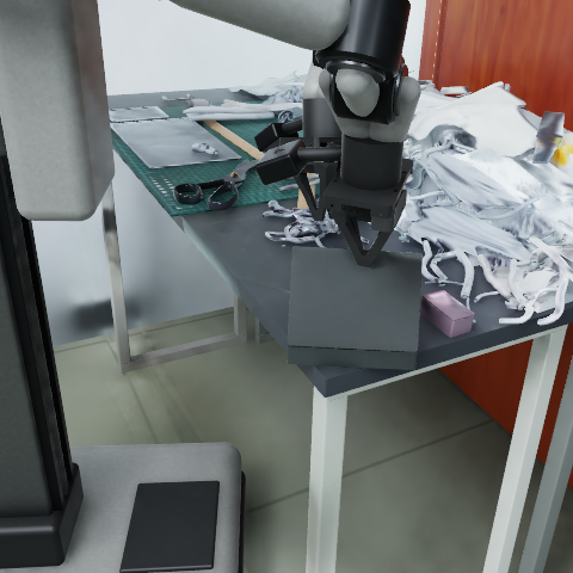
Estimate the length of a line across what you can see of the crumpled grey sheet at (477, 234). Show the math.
True span ≈ 15.4 cm
Endpoints: (416, 220), (523, 245)
Apparent span = √((523 - 416)² + (245 - 220)²) = 110 px
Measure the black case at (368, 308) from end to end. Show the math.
True span ≈ 13.5 cm
Endpoints: (289, 304), (420, 311)
Apparent span = √((420 - 289)² + (311 - 304)²) = 131 px
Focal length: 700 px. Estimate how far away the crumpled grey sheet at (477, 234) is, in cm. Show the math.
Depth = focal length · true span / apparent span = 700 · 15.4 / 110 = 98.0 cm
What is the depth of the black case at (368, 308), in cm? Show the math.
Depth = focal length · true span / apparent span = 700 · 13.5 / 131 = 72.1 cm
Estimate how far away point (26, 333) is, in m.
0.975
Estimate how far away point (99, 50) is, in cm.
89.3
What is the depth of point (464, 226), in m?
1.005
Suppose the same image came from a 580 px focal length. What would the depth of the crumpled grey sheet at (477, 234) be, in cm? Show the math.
Depth = focal length · true span / apparent span = 580 · 15.4 / 110 = 81.2 cm
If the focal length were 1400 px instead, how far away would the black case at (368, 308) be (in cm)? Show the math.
Depth = focal length · true span / apparent span = 1400 · 13.5 / 131 = 144.3 cm
